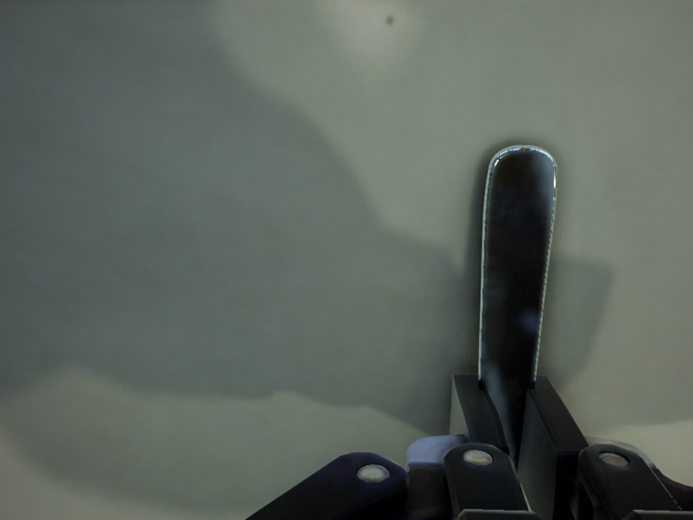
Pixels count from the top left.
Question: Does point (473, 451) or point (1, 111) sit farther from the camera?
Answer: Point (1, 111)

Question: Does point (616, 343) or point (486, 99) sit farther from the camera?
Answer: Point (616, 343)

Question: distance camera the fork seen at (504, 259)
Roughly is fine.
Answer: Approximately 15 cm

Question: Depth of point (413, 213) from the viewer? Roughly is fine.
Answer: Approximately 15 cm

Question: Camera distance of point (175, 146)? Roughly is fine.
Answer: Approximately 15 cm

Question: Point (102, 216) — depth? Roughly is fine.
Answer: Approximately 16 cm

